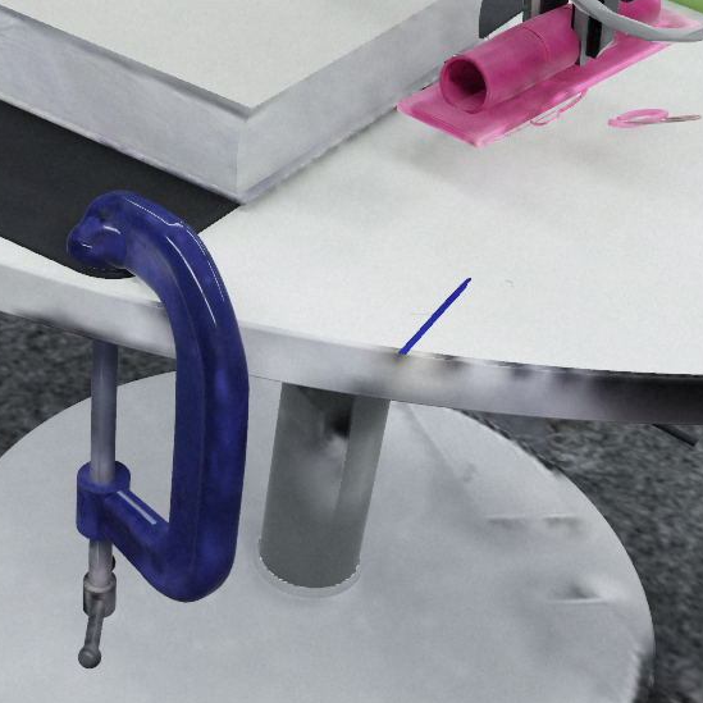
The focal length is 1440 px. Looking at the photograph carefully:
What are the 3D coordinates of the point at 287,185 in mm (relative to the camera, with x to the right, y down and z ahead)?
(-29, -74, 644)

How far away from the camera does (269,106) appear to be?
612mm

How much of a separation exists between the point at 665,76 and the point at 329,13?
0.701 ft

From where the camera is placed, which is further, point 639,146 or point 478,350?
point 639,146

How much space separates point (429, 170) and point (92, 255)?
18.2 centimetres

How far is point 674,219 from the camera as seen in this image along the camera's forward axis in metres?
0.667

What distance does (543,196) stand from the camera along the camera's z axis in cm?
66.8

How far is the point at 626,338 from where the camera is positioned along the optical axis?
58.1cm

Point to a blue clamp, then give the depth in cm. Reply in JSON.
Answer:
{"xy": [186, 570], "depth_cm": 59.8}

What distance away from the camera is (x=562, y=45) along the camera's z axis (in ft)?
2.165

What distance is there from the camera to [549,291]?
602 mm

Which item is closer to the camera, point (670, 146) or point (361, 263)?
point (361, 263)

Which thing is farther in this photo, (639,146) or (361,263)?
(639,146)

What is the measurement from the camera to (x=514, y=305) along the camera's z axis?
23.22 inches

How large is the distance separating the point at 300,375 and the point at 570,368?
0.104 meters

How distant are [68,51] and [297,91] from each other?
0.102 metres

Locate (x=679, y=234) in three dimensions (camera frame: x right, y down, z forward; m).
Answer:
(0.147, -0.052, 0.656)

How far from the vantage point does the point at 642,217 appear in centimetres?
66.5
